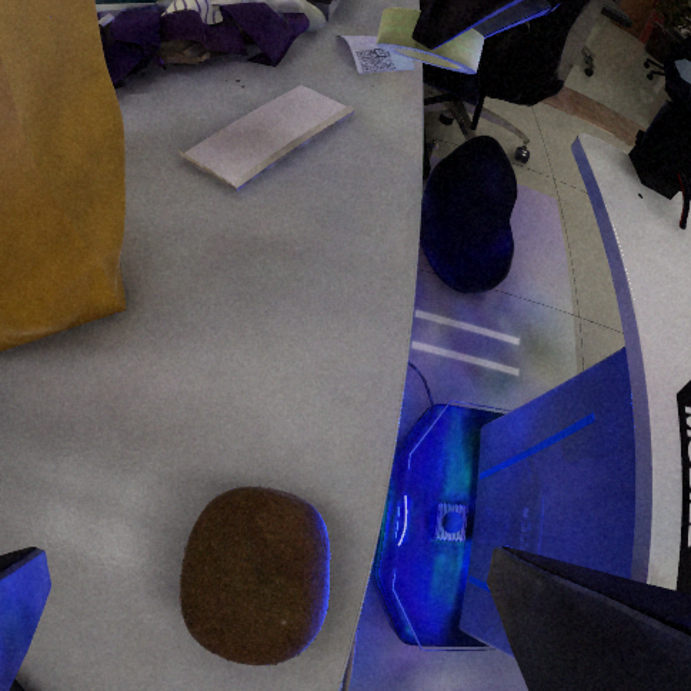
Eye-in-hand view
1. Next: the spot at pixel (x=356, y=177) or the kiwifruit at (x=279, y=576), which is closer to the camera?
The kiwifruit at (x=279, y=576).
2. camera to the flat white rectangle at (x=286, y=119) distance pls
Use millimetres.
283 millimetres.
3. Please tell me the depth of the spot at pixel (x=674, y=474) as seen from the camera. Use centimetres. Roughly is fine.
22 centimetres.
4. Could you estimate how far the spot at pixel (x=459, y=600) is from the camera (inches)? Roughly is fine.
28 inches.
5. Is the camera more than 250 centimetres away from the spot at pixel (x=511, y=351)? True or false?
False.
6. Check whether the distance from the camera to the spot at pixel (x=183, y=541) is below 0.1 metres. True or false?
False.
